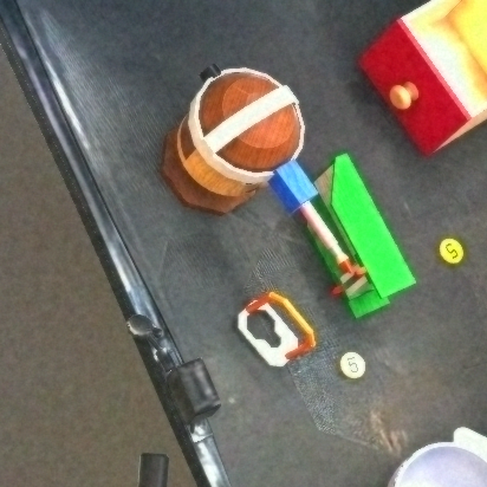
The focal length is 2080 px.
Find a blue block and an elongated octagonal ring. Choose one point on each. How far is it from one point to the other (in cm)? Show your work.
Blue block: at (302, 187), depth ≈ 178.3 cm
Elongated octagonal ring: at (264, 349), depth ≈ 183.6 cm
Gap in the image plane ≈ 14.4 cm
Depth gap = 183.6 - 178.3 = 5.3 cm
Straight-line distance = √(gap in the image plane² + depth gap²) = √(14.4² + 5.3²) = 15.3 cm
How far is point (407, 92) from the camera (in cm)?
193.0
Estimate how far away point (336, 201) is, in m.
1.855
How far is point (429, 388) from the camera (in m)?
1.908
